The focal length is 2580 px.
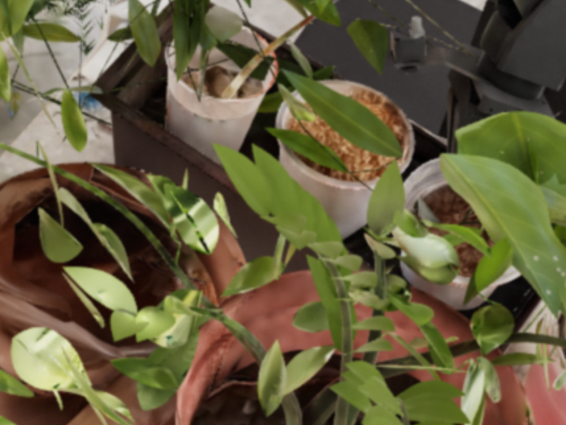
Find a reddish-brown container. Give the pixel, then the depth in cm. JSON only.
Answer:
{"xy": [27, 198], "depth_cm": 210.5}

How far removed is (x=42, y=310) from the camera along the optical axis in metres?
2.106

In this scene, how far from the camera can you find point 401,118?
2.137 m

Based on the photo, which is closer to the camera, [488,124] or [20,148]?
[488,124]

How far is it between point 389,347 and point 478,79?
462mm

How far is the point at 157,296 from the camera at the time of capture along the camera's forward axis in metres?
2.132

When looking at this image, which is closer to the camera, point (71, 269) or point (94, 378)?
point (71, 269)

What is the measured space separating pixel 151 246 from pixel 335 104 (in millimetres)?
217

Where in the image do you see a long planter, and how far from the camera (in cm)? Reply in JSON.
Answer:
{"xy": [131, 106], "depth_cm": 220.4}

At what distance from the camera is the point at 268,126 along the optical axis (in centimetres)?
223.1

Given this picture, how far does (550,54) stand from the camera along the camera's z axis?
2034 millimetres

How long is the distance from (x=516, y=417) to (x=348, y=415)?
0.159 metres

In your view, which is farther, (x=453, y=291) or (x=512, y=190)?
(x=453, y=291)

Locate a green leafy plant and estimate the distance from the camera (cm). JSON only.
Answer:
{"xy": [499, 152], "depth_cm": 184.9}

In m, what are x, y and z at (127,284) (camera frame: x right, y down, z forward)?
(-0.129, 0.059, 2.138)

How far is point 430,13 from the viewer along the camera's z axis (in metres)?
3.237

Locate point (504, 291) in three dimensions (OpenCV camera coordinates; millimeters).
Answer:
(184, 65, 2144)

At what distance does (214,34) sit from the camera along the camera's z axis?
2.058 m

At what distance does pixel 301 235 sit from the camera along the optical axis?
1.468 m

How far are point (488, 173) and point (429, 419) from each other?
0.902ft
